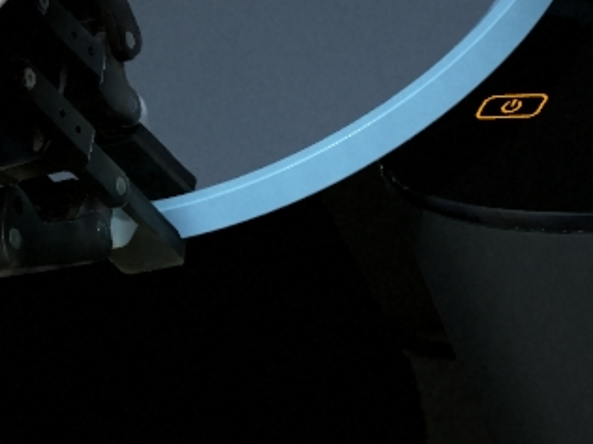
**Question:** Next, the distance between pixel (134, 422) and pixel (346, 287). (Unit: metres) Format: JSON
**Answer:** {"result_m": 0.12}

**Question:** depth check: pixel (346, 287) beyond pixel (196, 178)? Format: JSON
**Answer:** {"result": true}

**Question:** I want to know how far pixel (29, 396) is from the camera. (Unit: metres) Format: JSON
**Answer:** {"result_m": 1.45}

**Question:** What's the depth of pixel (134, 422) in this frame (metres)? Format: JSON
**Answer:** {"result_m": 1.49}

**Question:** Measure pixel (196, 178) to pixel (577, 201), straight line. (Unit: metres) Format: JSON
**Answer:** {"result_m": 0.11}

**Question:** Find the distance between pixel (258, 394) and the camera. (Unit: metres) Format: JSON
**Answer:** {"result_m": 1.55}

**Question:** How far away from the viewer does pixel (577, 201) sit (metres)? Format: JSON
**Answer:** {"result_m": 1.34}

